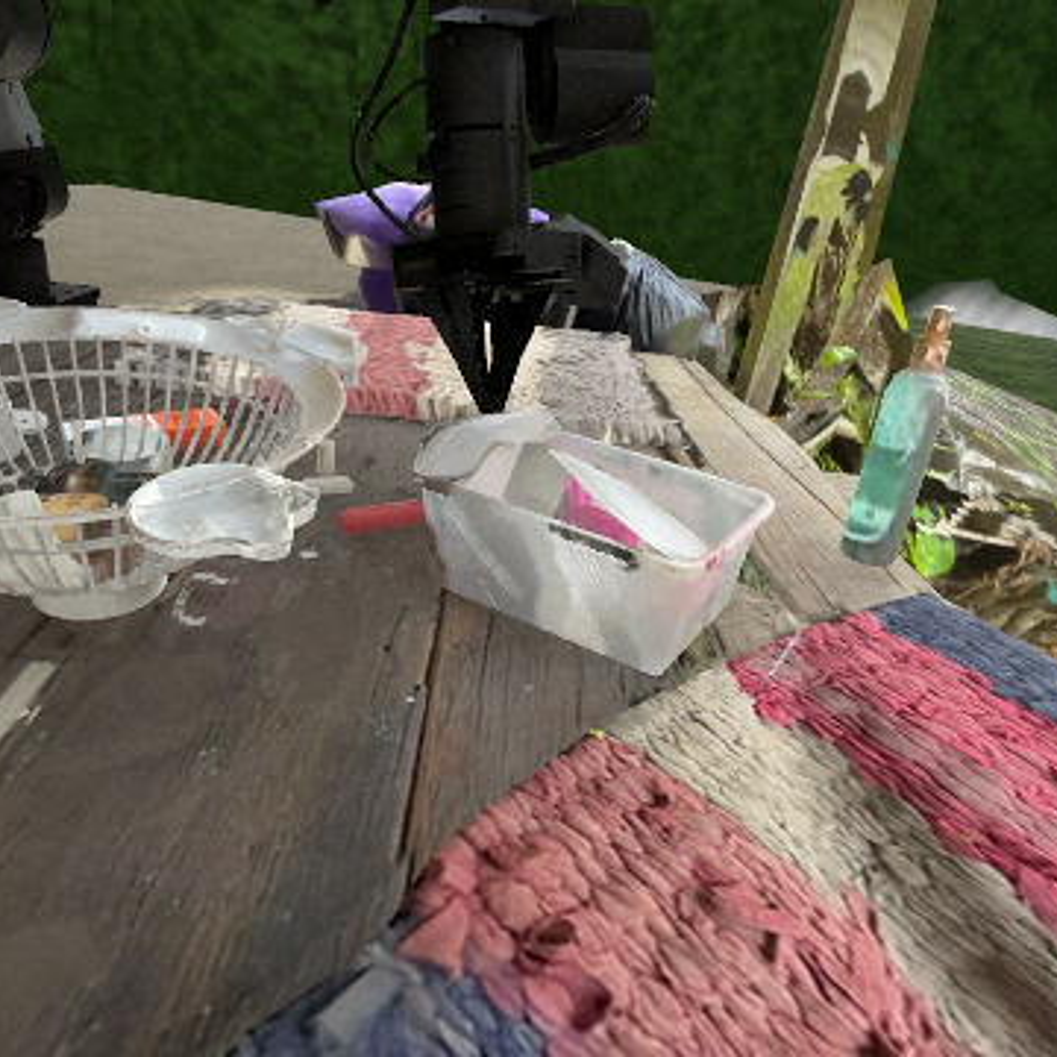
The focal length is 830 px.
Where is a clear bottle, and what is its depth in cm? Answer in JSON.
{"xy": [914, 415], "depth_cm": 47.1}
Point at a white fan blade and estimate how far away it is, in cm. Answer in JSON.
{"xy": [529, 477], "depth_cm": 40.8}
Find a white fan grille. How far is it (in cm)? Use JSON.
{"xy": [107, 562], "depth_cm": 35.3}
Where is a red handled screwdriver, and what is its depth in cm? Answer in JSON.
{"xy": [365, 524], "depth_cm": 48.3}
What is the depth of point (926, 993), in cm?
24.5
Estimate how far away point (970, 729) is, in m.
0.352
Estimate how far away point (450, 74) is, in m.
0.441
